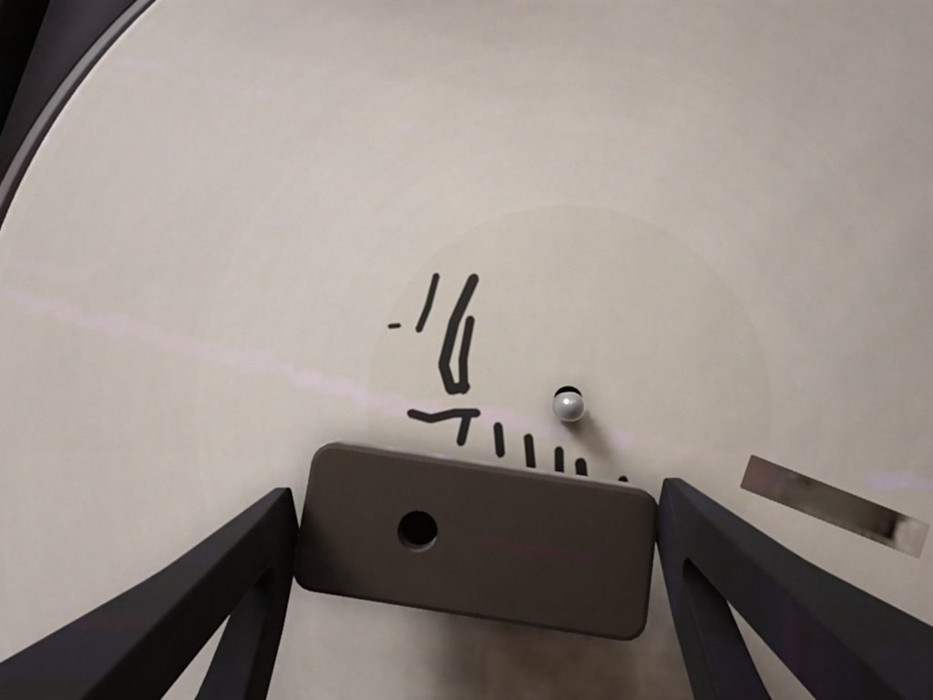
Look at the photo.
For the dark rectangular block located at <537, 546>, the width is 2.9 cm.
Relative to the camera, the dark rectangular block located at <537, 546> sits at a depth of 11.1 cm.
The longest side of the dark rectangular block located at <537, 546> is approximately 6.8 cm.
